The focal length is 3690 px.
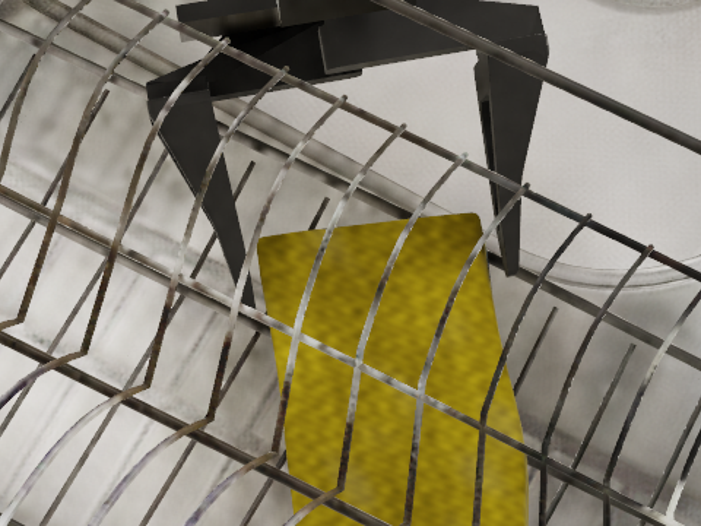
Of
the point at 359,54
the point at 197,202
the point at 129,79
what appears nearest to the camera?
the point at 197,202

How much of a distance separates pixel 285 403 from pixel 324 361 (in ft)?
0.384

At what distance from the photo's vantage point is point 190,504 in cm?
125.9

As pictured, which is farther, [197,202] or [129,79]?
[129,79]

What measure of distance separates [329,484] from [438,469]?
3.6 cm

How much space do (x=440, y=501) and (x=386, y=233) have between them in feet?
0.307

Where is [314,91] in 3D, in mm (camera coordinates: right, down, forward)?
(-11, -51, 1103)

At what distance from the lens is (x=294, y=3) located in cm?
111.6

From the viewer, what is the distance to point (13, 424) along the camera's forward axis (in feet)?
4.174

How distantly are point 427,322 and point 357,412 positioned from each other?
0.038m

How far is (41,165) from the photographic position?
131.1 centimetres

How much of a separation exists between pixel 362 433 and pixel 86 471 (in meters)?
0.115

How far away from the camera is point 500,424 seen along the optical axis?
1199mm

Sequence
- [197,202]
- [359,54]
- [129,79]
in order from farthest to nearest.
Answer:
1. [129,79]
2. [359,54]
3. [197,202]

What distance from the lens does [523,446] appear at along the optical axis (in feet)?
3.518

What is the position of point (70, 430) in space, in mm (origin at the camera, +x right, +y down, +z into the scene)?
(-80, 48, 1053)

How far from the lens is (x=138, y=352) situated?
1282 mm

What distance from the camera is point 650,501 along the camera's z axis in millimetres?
1215

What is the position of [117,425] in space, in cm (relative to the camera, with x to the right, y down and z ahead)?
(-8.0, 5.6, 127.1)

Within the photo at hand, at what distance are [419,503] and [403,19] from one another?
15.6 centimetres

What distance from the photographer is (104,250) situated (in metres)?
1.256

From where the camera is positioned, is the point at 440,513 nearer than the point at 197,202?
No
